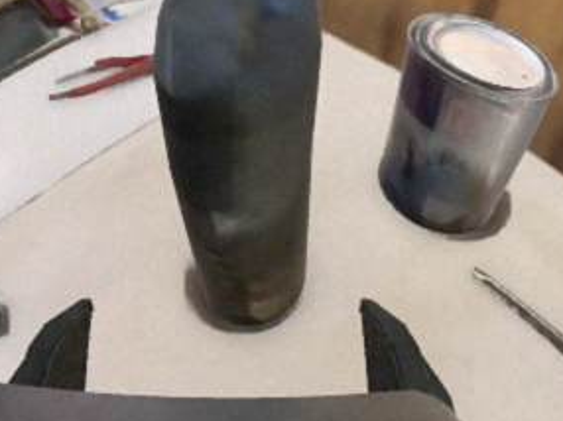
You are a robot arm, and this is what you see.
- Between the paint can at column 459, row 181 and the dark grey bottle at column 221, row 168, what's closest to the camera?
- The dark grey bottle
- What depth does the camera see the spot at pixel column 174, row 65 at?
- Roughly 0.153 meters
- Say the depth of the spot at pixel column 144, row 400.
- Roughly 0.025 meters
- From the viewpoint of this shot, is the spot at pixel column 162, row 44 under 0.23 meters away? Reply YES or NO.
- YES
- If you measured from the camera, would the spot at pixel column 34, row 416 or the spot at pixel column 256, row 229 be closer?
- The spot at pixel column 34, row 416
- How far away from the viewer does the spot at pixel column 60, row 370 sit?
- Roughly 0.095 meters
